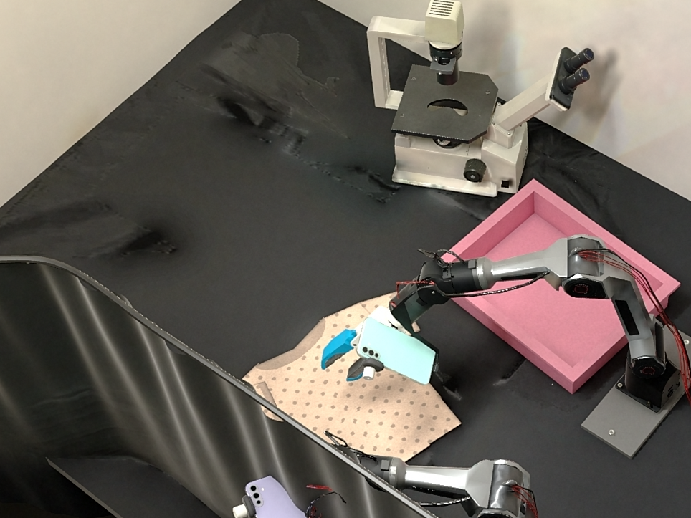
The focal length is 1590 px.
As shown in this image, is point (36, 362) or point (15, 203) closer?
point (36, 362)

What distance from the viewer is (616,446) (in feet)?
9.547

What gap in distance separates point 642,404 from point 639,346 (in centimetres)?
17.7

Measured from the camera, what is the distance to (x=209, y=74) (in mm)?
3573

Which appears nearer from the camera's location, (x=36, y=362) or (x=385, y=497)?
(x=385, y=497)

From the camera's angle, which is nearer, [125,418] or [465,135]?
[125,418]

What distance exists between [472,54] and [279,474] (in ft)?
4.065

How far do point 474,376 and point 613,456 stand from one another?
12.16 inches

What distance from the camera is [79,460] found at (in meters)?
3.026

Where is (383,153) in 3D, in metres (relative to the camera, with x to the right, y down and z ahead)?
(0.082, -0.224, 3.386)

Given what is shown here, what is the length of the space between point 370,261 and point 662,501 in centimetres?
77.0

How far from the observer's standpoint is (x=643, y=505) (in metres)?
2.849

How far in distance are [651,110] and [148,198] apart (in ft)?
3.494

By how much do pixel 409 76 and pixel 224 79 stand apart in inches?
20.07

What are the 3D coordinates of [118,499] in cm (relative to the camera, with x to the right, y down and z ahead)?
(-42.4, 44.8, 296.9)

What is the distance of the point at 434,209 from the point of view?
328.5 cm

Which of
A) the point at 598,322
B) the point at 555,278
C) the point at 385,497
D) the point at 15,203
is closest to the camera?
the point at 385,497

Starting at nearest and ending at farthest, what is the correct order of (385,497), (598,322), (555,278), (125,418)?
(385,497) → (555,278) → (125,418) → (598,322)

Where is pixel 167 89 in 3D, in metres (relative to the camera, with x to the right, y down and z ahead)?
(-0.398, -0.380, 3.557)

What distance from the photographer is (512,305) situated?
3122 millimetres

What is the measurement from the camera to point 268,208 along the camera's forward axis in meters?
3.334

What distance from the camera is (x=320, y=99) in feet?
11.468

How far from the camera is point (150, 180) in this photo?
3.411 m
